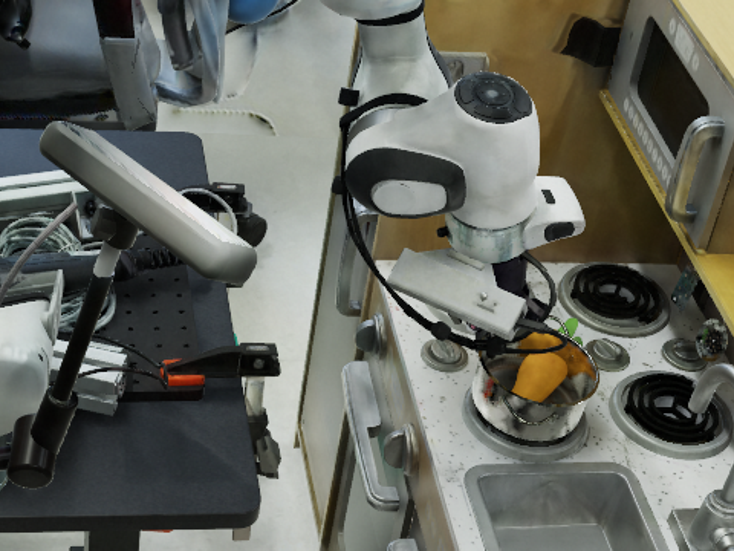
From where the picture was taken, the spot at pixel (409, 383) is about 168 cm away.
In this image, the depth of the microwave door @ (669, 66) is roughly 160 cm.
The straight-line distance between the oven knob @ (392, 443) and the spot at pixel (220, 68) is 90 cm.
Comparing how far the faucet @ (719, 374) and the spot at pixel (571, 26) are from the camera, the nearer is the faucet @ (719, 374).
The spot at pixel (404, 521) has a depth from the camera of 169 cm.
In camera coordinates, the oven knob @ (392, 443) has a depth of 166 cm.
Measured in 3D, the distance from the faucet @ (719, 374) to the microwave door @ (669, 66) is 34 cm.
Between the spot at pixel (220, 68) and the spot at pixel (405, 234), the more distant from the lens is the spot at pixel (220, 68).
